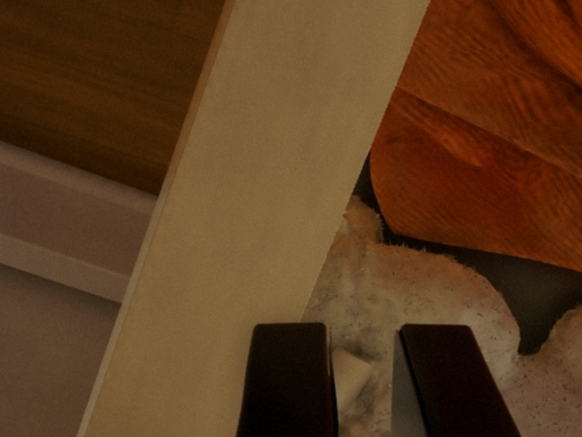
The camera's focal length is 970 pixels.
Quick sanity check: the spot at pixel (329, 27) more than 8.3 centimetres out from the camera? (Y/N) Y
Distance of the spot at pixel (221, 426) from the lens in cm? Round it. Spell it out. fourteen centimetres
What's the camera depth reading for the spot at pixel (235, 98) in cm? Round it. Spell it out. twelve centimetres
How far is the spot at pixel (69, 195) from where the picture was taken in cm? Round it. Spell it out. eighty-two centimetres
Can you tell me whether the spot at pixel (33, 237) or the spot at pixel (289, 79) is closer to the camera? the spot at pixel (289, 79)
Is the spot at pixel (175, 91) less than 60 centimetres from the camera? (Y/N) N
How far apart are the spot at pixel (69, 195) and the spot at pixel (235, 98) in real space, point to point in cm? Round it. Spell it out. seventy-two centimetres
